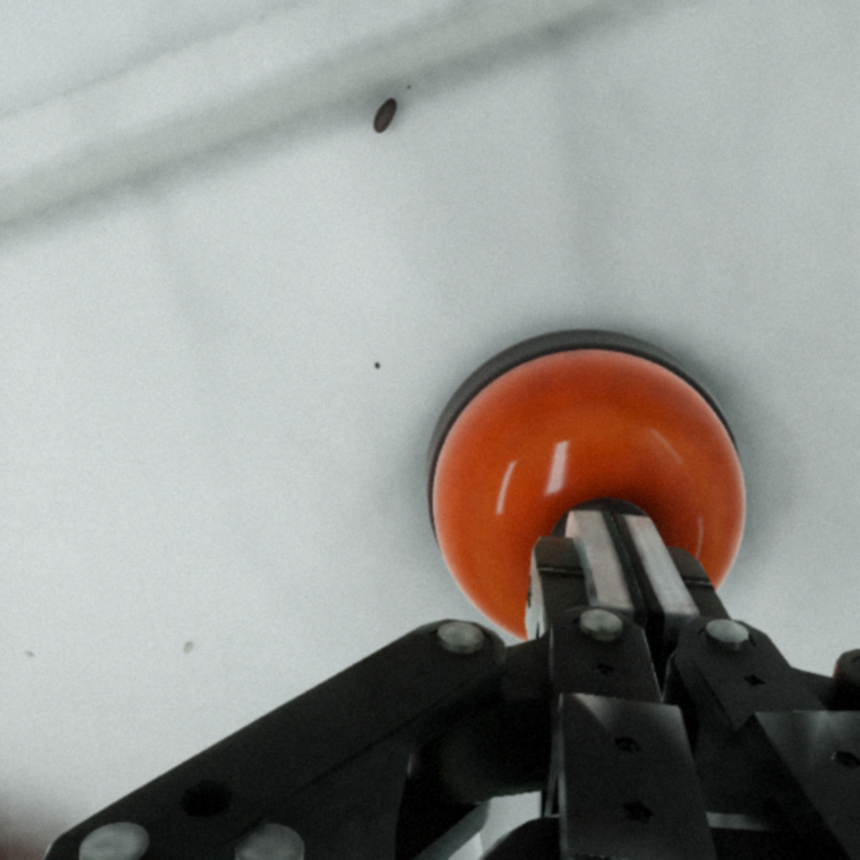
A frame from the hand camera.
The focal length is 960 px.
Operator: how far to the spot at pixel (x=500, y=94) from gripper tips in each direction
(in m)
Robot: Left by 0.016 m, up by 0.079 m, forward by 0.059 m.
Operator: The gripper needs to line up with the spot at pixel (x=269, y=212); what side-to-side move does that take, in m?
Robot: Left by 0.066 m.
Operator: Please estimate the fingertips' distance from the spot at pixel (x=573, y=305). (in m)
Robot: 0.068 m.
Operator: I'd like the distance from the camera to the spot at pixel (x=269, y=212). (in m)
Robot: 0.207 m.
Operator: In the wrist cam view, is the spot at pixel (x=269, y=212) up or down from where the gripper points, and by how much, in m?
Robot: Up by 0.055 m.
